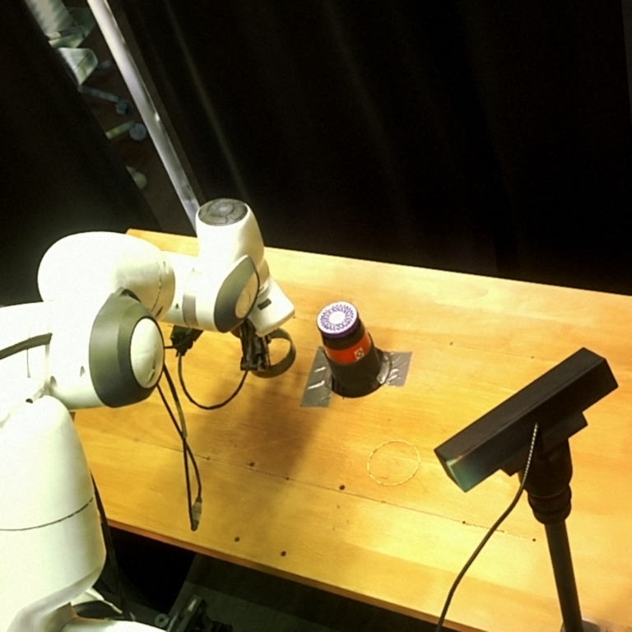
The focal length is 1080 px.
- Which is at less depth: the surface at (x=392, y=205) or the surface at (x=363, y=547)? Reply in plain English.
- The surface at (x=363, y=547) sits closer.
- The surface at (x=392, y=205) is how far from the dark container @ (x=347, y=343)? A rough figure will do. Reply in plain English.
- The distance is about 2 ft.
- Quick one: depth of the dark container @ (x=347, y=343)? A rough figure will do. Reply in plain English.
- 5 ft, roughly.
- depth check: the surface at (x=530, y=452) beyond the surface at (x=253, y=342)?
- no
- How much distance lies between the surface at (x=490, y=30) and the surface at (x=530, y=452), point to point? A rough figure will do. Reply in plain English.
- Looks like 3 ft.
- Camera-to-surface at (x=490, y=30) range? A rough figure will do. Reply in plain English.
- Estimated at 6 ft.
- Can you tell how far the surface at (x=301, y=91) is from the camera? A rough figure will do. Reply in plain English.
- Roughly 7 ft.
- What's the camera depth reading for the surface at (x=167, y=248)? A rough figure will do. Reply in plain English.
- Looks like 7 ft.
